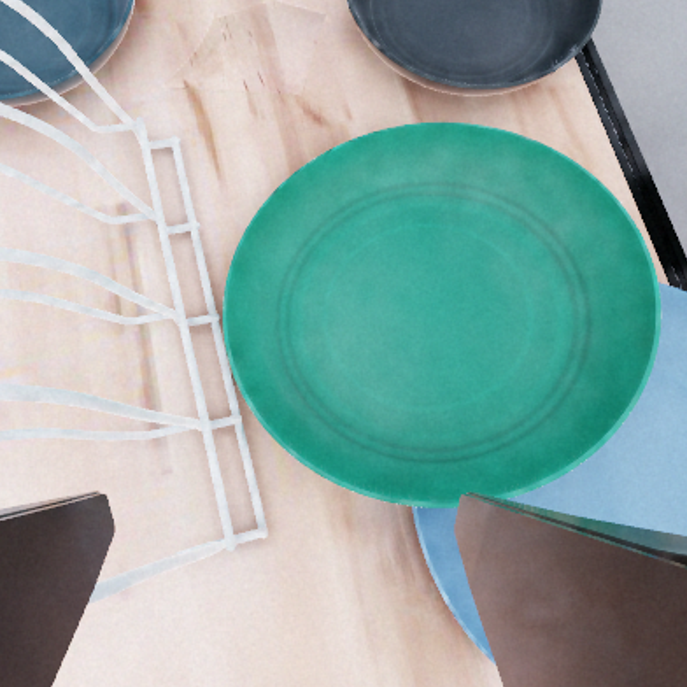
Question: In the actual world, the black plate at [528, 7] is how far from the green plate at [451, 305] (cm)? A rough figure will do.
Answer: Close to 27 cm.

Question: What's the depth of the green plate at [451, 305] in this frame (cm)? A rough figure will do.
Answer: Roughly 35 cm.

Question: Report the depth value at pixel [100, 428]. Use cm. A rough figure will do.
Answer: Somewhere near 35 cm.

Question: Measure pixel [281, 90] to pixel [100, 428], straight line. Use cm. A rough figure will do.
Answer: Straight line: 28 cm.

